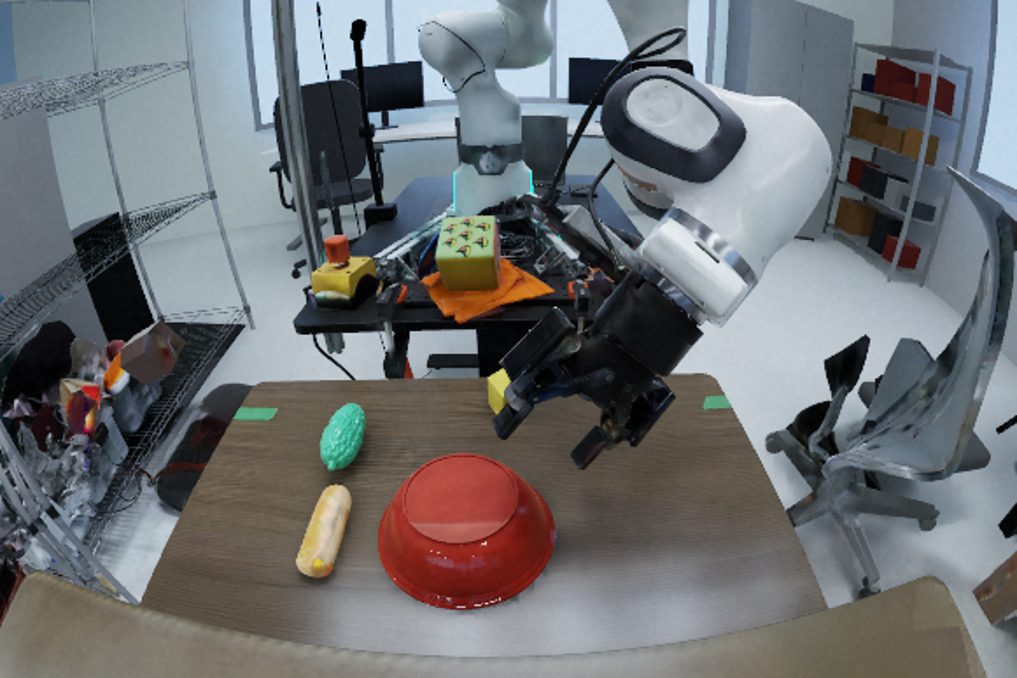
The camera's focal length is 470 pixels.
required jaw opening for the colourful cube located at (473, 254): 10.8 cm
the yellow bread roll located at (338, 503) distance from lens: 39.8 cm
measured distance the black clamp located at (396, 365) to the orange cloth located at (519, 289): 20.3 cm
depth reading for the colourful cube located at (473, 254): 59.4 cm
